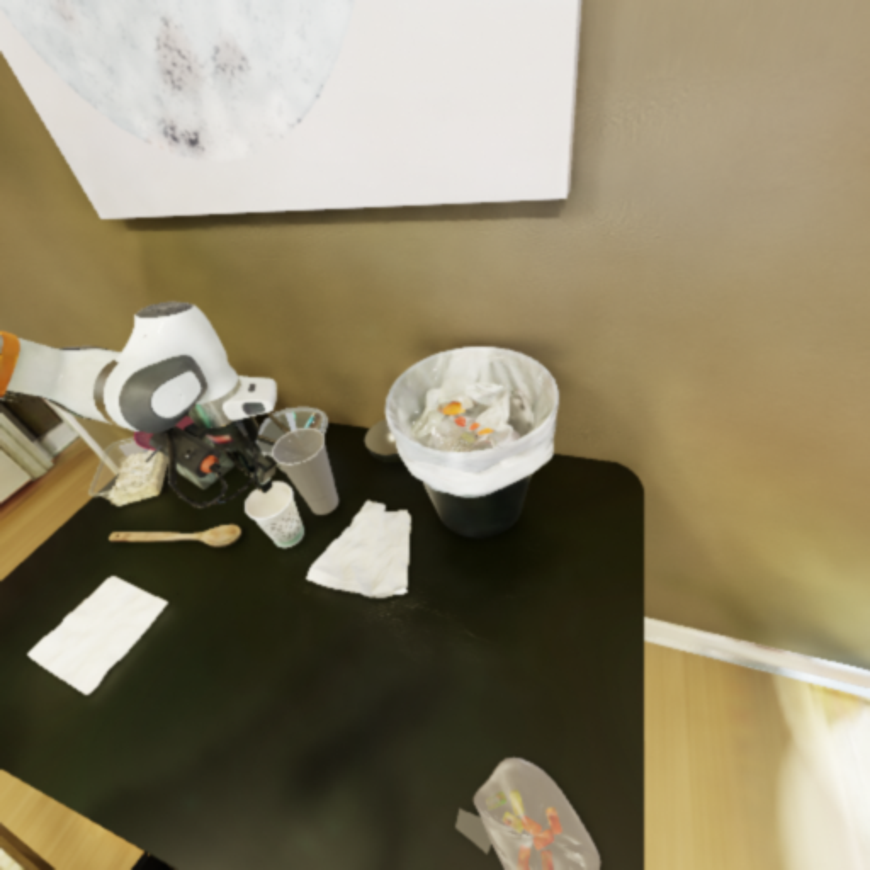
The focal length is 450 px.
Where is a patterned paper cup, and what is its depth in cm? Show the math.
Position in the image: (284, 525)
Endpoints: (263, 529), (293, 498)
Apparent span = √((293 - 263)² + (529 - 498)²) = 43 px
True span ≈ 7.6 cm
Distance from the camera = focal length × true span / apparent span = 450 × 7.6 / 43 = 79.5 cm
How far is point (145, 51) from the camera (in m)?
0.645
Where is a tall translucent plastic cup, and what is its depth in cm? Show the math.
Position in the image: (305, 452)
Endpoints: (288, 433), (338, 501)
Apparent span = √((338 - 288)² + (501 - 433)²) = 84 px
True span ≈ 17.2 cm
Distance from the camera = focal length × true span / apparent span = 450 × 17.2 / 84 = 92.1 cm
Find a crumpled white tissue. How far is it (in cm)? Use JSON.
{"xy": [371, 539], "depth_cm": 85.7}
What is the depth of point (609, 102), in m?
0.550
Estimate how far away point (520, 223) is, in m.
0.677
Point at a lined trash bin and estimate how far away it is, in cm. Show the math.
Position in the image: (529, 378)
Endpoints: (397, 448), (556, 387)
Apparent span = √((556 - 397)² + (448 - 387)²) = 170 px
True span ≈ 26.8 cm
Distance from the camera = focal length × true span / apparent span = 450 × 26.8 / 170 = 70.9 cm
